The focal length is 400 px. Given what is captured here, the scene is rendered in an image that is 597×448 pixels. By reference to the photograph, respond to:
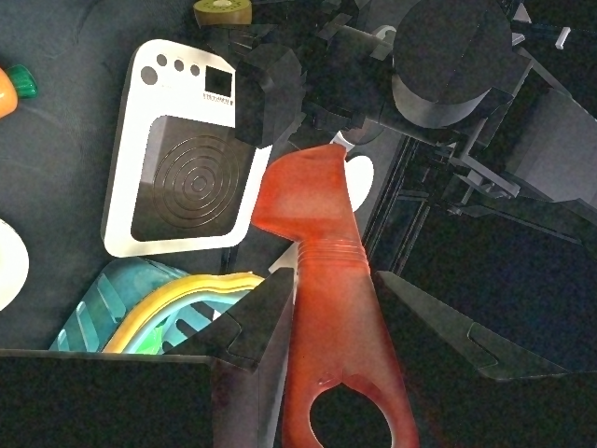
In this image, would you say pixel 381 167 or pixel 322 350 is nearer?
pixel 322 350

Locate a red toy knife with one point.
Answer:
(344,333)

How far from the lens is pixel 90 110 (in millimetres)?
306

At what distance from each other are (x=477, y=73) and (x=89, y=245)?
329 mm

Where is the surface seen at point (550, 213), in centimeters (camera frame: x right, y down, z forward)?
(30.9, -1.3, 48.2)

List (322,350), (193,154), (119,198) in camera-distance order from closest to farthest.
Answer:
1. (322,350)
2. (119,198)
3. (193,154)

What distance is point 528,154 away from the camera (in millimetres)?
256

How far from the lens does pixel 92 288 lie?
0.359 m

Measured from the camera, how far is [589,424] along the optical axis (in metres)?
0.039

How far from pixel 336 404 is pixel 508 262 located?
425 mm

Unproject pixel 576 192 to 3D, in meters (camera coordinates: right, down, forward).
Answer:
(0.195, -0.022, 0.277)

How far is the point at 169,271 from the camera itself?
0.370 meters

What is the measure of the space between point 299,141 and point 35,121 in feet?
0.653

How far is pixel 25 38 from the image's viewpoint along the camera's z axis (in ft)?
0.852

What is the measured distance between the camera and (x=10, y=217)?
0.300 meters

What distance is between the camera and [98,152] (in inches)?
12.73

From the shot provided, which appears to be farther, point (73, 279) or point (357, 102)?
point (73, 279)
